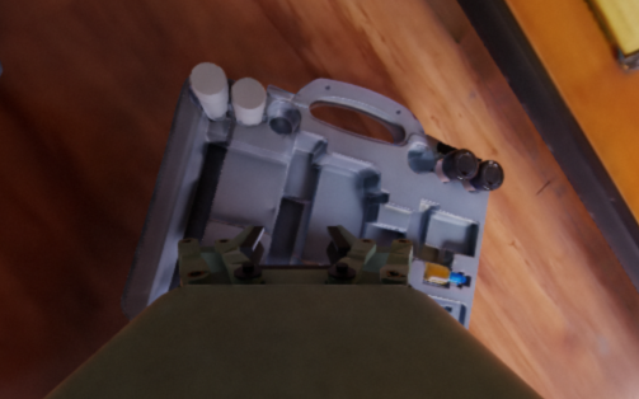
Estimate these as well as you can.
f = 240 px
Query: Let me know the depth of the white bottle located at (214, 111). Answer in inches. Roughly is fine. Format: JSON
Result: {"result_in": 9}
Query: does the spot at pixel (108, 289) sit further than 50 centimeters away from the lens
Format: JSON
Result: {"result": false}
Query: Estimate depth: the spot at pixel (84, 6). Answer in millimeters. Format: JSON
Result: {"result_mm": 274}
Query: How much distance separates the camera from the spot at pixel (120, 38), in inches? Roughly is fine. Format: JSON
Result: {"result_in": 11}
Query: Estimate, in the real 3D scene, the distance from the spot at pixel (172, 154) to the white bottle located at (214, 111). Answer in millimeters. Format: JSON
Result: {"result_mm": 61}
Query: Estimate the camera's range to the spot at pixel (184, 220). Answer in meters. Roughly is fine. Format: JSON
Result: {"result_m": 0.24}
